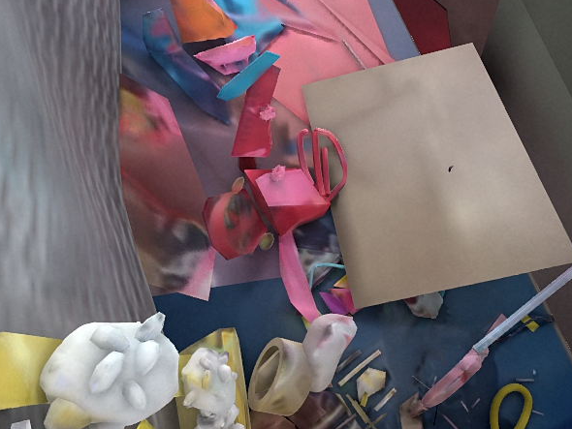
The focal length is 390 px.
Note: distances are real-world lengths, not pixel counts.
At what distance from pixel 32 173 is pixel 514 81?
2108 millimetres

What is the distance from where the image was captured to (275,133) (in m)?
0.706

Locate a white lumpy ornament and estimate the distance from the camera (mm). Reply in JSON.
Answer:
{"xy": [144, 362], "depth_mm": 260}

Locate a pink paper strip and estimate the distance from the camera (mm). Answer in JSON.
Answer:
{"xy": [295, 286], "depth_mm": 551}

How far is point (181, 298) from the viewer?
1.921 ft

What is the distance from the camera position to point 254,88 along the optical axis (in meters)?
0.487

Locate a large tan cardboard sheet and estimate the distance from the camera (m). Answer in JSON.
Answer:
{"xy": [459, 237], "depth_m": 0.561}

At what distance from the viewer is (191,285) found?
0.588 meters

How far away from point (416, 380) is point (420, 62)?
1.773ft

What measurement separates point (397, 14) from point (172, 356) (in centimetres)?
83.3

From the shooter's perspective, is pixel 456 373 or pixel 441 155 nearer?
pixel 456 373

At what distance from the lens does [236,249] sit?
22.08 inches

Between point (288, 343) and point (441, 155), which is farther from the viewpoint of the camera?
point (441, 155)

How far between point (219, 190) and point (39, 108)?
28.2 centimetres

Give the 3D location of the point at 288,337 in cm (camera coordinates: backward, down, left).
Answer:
(-56.6, 17.8, -0.5)

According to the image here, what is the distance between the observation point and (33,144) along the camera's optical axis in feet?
1.265

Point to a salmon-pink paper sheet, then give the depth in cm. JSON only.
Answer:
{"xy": [320, 64], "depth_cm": 77.1}

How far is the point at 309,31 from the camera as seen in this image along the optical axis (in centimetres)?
79.7

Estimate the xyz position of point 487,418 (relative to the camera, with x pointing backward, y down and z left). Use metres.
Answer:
(-0.526, 0.287, -0.283)

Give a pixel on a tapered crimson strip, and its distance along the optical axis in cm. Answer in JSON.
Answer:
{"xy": [253, 133], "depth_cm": 55.0}

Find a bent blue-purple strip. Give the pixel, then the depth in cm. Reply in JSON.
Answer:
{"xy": [165, 41], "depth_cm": 73.1}

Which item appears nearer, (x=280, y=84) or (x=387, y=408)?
(x=387, y=408)

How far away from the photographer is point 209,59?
0.738 m
